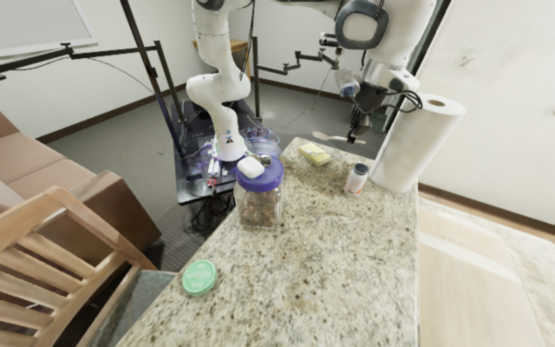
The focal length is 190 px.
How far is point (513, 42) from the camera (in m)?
1.168
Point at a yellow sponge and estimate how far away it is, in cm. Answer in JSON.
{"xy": [317, 159], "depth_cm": 73.3}
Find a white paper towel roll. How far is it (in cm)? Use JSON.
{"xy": [405, 163], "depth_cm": 56.7}
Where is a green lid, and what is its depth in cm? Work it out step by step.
Location: (200, 275)
Edges: (188, 266), (210, 289)
Apparent size = √((210 - 188)² + (289 - 266)²) = 32 px
Physical size ≈ 7.3 cm
Distance = focal length · physical size / apparent size = 190 · 7.3 / 32 = 43.3 cm
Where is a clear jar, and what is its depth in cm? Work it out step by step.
Location: (251, 203)
Edges: (235, 199), (282, 199)
Apparent size = 282 - 235 = 47 px
Physical size ≈ 11.2 cm
Distance = focal length · physical size / apparent size = 190 · 11.2 / 47 = 45.3 cm
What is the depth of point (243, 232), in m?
0.525
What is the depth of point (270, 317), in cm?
39.1
